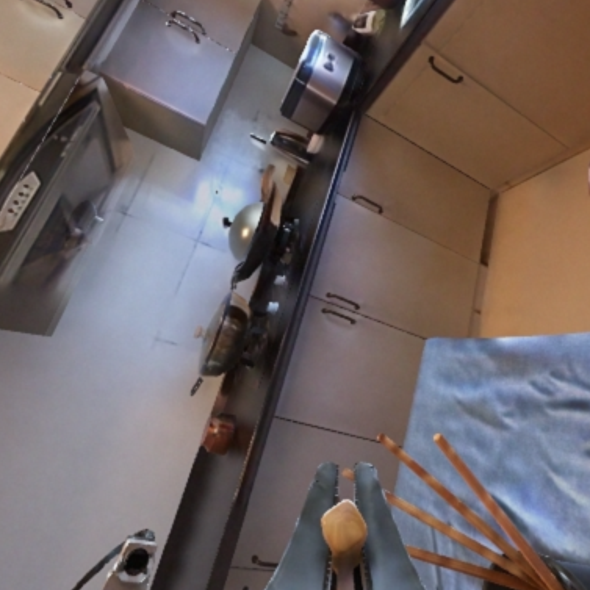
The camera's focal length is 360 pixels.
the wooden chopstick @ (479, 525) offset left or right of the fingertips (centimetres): 9 right
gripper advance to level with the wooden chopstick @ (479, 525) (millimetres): 91
